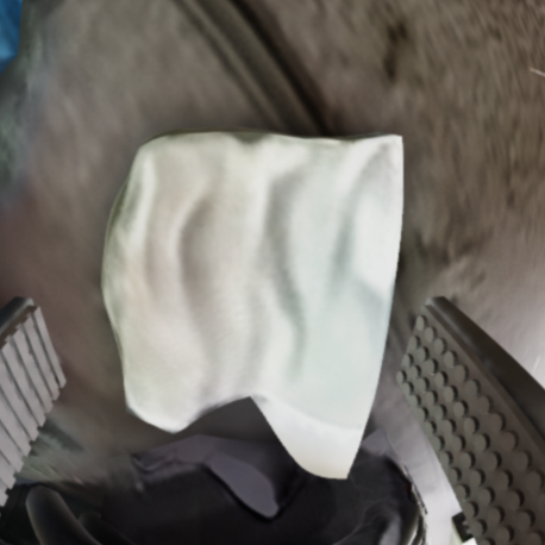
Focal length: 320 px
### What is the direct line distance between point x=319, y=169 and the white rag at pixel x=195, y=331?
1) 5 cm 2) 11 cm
1

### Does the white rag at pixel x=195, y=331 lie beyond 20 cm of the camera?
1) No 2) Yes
1

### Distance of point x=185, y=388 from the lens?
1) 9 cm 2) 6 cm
1

